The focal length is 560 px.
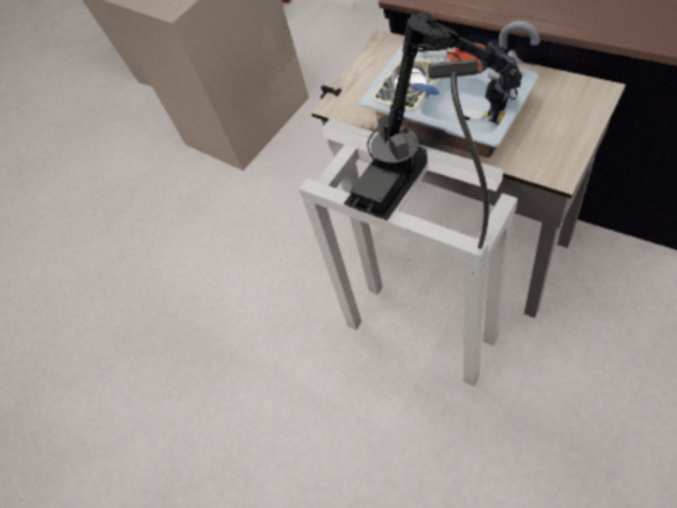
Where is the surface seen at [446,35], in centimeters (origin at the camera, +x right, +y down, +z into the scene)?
(21.6, -43.6, 110.6)

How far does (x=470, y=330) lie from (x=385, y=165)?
52.4 centimetres

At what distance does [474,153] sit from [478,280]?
379 millimetres

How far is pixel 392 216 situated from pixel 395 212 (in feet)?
0.05

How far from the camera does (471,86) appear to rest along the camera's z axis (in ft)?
4.86

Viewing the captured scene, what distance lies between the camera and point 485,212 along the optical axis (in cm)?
109.8

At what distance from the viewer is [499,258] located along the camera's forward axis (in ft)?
4.82

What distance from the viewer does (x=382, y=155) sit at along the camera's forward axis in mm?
1328

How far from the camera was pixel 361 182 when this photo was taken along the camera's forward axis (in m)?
1.34

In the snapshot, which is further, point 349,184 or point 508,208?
point 349,184

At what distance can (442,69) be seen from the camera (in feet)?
3.42

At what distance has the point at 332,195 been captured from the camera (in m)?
1.40

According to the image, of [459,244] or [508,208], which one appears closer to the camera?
[459,244]

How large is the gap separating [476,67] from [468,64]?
1.4 centimetres

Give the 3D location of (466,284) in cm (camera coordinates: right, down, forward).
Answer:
(31.1, 7.4, 134.5)

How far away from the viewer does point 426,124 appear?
1405 mm

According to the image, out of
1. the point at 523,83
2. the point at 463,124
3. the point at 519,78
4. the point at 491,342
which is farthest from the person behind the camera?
the point at 491,342

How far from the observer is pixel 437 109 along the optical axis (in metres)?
1.50

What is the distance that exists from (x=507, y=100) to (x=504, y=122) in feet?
0.30

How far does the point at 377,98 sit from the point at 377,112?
0.04m

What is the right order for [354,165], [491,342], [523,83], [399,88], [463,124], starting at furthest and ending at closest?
[491,342] > [354,165] > [523,83] > [399,88] > [463,124]

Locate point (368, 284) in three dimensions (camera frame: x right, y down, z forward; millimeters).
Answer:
(112, 112, 2050)
